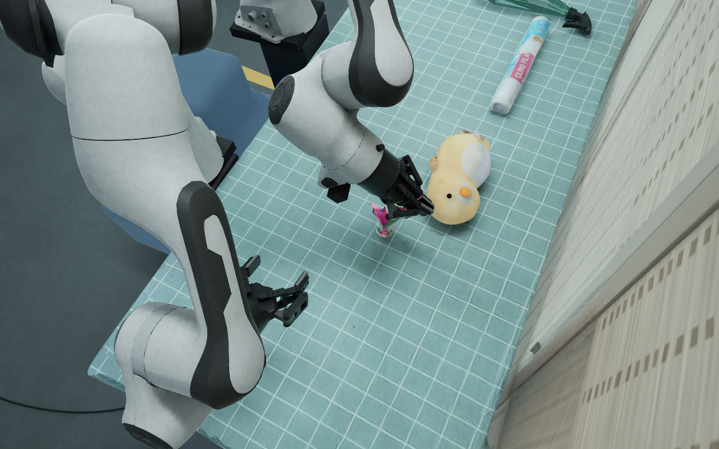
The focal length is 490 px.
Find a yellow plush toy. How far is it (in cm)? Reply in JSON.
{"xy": [460, 169], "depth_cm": 97.7}
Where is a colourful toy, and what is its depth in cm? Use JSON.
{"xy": [387, 231], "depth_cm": 98.3}
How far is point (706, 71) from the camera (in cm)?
45.4
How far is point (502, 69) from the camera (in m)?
1.203
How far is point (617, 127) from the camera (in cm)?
84.4
